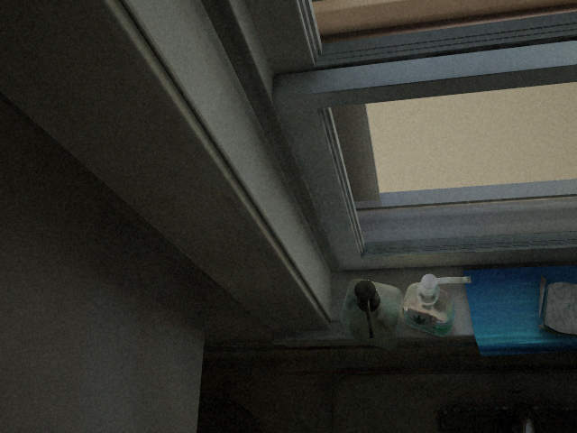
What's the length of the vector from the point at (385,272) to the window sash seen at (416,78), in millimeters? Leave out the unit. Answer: 463
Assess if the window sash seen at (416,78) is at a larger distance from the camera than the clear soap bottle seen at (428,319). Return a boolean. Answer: False
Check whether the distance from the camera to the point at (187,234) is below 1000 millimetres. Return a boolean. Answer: True
